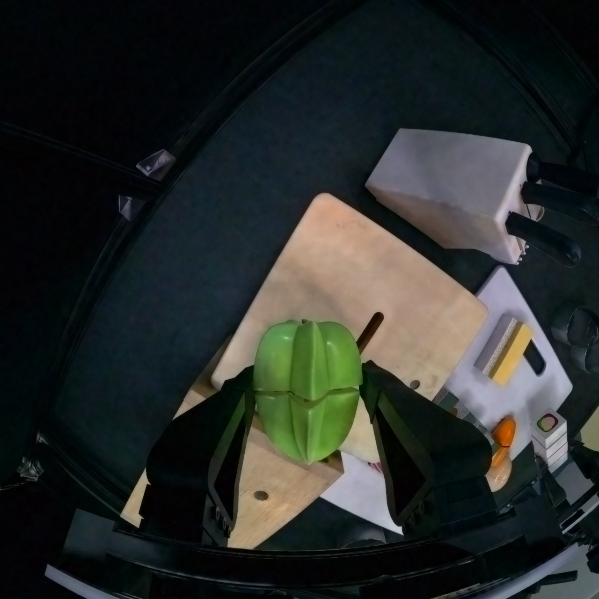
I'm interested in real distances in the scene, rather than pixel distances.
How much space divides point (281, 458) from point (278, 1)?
1.260 feet

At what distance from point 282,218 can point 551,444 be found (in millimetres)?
408

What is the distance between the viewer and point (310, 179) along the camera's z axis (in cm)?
27.6

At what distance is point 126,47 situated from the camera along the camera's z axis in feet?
0.377

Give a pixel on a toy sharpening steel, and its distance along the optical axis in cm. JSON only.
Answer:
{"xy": [568, 178], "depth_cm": 12.2}

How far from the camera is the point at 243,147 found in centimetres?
27.0

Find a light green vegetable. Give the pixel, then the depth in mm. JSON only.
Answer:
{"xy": [327, 358], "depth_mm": 129}

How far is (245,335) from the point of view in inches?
7.41

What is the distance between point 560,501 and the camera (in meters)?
0.189

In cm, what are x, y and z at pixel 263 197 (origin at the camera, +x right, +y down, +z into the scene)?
(-3.6, -10.0, 27.9)

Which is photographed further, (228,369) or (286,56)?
(286,56)

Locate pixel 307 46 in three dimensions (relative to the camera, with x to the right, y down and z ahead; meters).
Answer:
(0.009, -0.282, 0.247)

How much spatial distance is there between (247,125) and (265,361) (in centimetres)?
24.9

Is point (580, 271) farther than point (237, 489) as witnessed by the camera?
Yes

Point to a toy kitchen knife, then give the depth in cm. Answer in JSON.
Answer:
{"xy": [576, 209], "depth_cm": 11.9}

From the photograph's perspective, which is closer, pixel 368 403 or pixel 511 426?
pixel 368 403

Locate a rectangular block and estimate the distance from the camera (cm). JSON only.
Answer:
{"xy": [485, 359], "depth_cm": 28.5}

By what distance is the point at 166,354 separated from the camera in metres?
0.310

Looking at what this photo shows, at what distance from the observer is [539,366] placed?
31.2cm

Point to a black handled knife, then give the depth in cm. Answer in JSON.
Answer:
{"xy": [538, 233], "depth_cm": 13.4}

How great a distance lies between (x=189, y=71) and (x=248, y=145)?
0.100m

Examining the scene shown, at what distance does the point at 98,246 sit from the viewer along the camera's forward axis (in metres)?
0.268
